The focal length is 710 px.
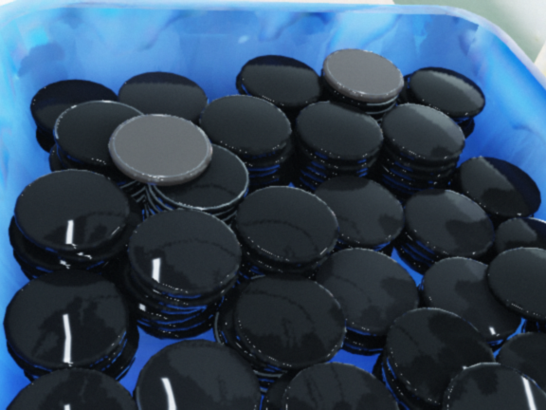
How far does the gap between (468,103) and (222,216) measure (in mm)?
134

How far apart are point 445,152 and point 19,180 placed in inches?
6.55

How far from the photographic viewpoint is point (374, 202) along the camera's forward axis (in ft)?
0.91

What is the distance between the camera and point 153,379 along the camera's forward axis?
0.21 m

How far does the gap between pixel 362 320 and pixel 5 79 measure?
0.16m

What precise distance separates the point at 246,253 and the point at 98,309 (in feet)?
0.17

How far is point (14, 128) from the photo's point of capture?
0.889ft

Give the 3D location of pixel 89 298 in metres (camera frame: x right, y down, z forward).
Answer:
(-0.057, 0.029, 0.223)

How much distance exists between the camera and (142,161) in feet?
0.82

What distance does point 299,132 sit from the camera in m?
0.29

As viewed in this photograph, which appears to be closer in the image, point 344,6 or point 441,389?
point 441,389

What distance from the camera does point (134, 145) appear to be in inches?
10.07

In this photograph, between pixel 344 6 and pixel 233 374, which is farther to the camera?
pixel 344 6

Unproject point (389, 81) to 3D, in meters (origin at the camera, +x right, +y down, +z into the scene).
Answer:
(0.051, -0.054, 0.313)

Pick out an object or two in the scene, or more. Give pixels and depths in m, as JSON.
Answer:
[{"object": "black cover", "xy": [295, 314], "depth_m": 0.226}, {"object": "round cover", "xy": [150, 146], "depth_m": 0.257}]

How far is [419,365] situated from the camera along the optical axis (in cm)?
22.1

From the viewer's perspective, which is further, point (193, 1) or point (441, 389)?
point (193, 1)

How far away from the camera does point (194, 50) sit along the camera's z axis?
1.043 ft
